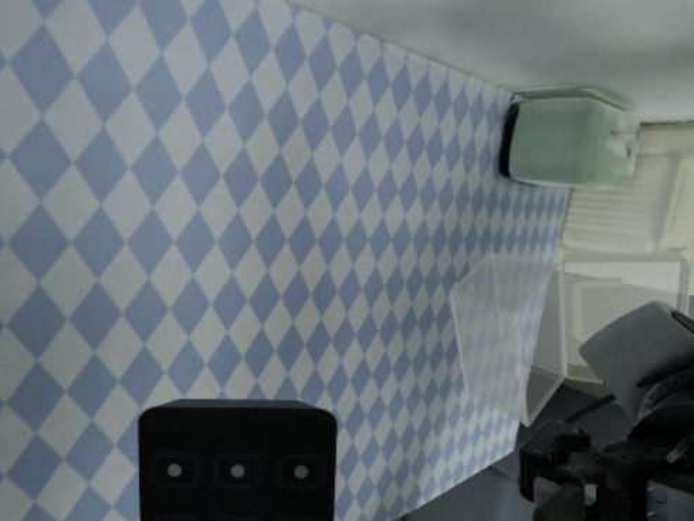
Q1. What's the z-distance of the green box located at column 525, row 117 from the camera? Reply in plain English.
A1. It's 622 mm away.

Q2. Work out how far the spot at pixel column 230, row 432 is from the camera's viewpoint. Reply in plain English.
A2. Approximately 92 mm.

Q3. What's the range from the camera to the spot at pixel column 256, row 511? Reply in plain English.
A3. I'd estimate 96 mm.

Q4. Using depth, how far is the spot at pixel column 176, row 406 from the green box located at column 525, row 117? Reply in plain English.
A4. That's roughly 625 mm.

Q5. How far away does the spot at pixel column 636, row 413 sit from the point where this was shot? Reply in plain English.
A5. I'd estimate 366 mm.

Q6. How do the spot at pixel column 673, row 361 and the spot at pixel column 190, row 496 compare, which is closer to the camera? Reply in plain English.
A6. It's the spot at pixel column 190, row 496.

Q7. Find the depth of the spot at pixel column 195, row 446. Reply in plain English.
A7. The camera is 90 mm from the spot at pixel column 195, row 446.

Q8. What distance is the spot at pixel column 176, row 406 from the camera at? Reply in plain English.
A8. Somewhere near 90 mm.

